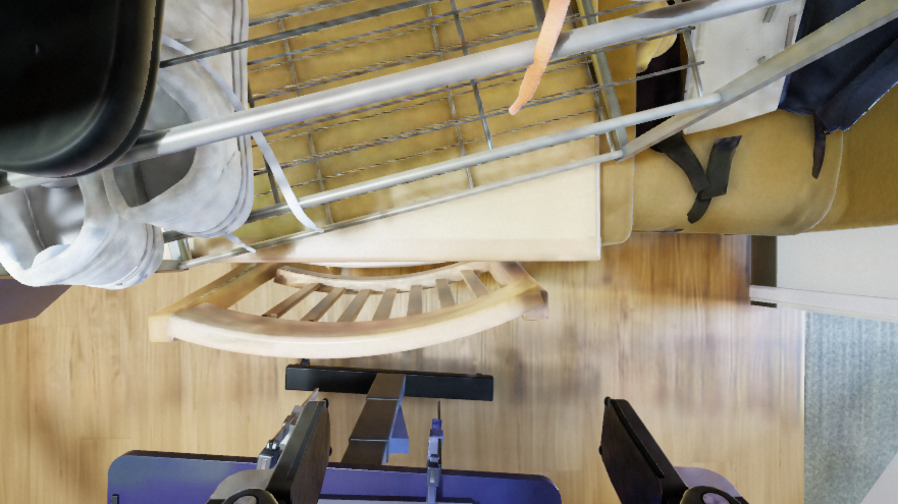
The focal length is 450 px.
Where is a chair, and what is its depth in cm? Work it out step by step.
Position in the image: (303, 336)
Opposite edges: (155, 311), (549, 308)
Span in pixels = sqrt((549 - 155)^2 + (311 - 308)^2) = 394 px
Physical span ≈ 45.5 cm
Distance = focal length * physical span / span in pixels = 450 * 45.5 / 394 = 52.0 cm
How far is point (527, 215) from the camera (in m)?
0.606
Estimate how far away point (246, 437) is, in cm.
135.2
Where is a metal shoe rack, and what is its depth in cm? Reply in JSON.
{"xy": [639, 28], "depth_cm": 18.8}
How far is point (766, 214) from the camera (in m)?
0.936
